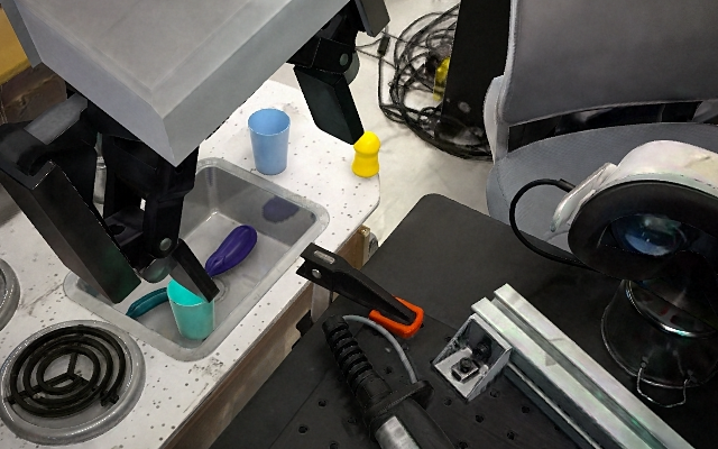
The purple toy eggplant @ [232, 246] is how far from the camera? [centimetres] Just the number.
98.7
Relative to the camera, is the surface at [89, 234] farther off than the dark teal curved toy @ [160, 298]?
No.
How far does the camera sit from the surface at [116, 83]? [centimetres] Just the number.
15.1
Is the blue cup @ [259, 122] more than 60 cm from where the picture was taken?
Yes.
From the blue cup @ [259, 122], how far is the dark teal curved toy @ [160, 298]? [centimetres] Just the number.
23.0
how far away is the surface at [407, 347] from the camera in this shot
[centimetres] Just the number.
66.0
